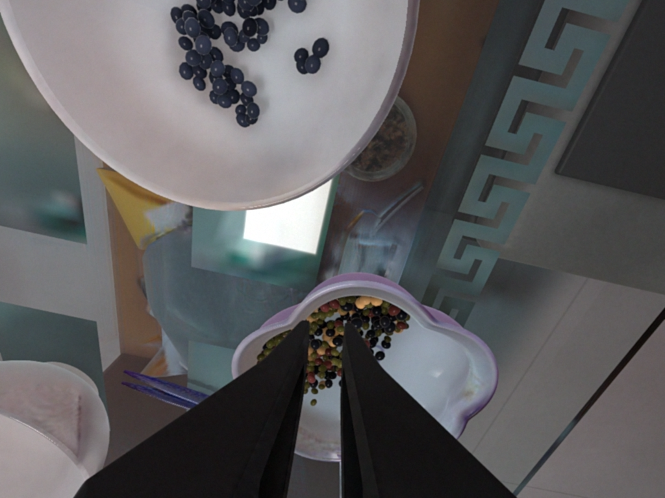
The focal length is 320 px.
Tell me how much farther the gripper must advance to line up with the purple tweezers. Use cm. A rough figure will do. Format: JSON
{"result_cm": 7}

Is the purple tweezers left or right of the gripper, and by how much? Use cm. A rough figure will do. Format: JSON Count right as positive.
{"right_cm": -12}

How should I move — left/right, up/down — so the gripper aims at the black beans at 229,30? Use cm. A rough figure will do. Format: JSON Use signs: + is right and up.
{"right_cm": -4, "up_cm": 10}

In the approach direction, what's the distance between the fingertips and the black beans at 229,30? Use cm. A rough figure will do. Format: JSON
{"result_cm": 6}

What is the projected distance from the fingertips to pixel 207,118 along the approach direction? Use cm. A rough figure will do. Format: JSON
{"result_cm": 6}

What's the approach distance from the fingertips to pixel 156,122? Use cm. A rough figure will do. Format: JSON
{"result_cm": 5}

